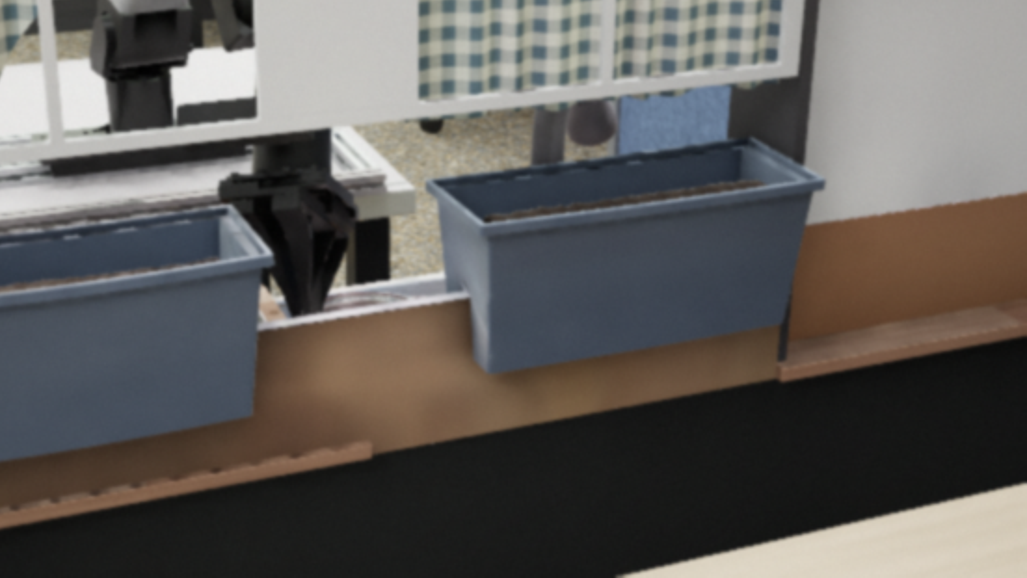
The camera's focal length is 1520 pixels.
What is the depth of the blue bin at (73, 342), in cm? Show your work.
True size ~ 14.0 cm
Opposite edges: (46, 228), (73, 449)
Size in pixels = sqrt((73 - 46)**2 + (449 - 228)**2) = 223 px
Depth = focal length * true size / size in pixels = 1520 * 14.0 / 223 = 95.4 cm
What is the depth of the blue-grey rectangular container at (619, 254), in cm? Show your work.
True size ~ 25.2 cm
Opposite edges: (444, 278), (803, 230)
Size in pixels = sqrt((803 - 444)**2 + (278 - 230)**2) = 362 px
Depth = focal length * true size / size in pixels = 1520 * 25.2 / 362 = 105.8 cm
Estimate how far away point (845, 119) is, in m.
1.126
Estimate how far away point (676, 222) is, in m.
1.013
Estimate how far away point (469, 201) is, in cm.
105.3
